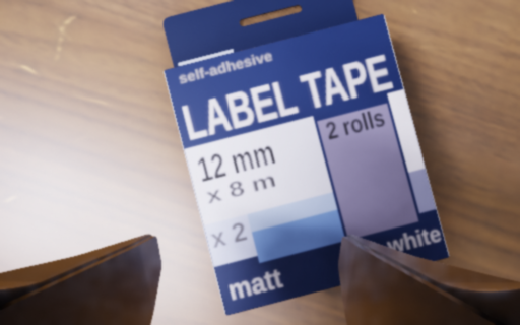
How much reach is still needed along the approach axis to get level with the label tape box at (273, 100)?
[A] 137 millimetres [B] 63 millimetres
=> [B]
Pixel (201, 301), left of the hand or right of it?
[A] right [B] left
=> [B]
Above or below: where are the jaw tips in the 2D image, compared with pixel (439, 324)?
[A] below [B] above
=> [B]
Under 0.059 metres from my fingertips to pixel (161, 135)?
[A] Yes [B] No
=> [B]
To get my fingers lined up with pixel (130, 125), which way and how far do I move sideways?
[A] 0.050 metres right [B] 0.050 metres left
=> [B]
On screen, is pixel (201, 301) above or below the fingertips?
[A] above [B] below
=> [B]
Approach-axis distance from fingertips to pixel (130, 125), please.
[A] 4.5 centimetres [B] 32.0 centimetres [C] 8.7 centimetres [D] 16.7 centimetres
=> [C]
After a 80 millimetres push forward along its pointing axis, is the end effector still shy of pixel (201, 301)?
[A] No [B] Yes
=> [A]
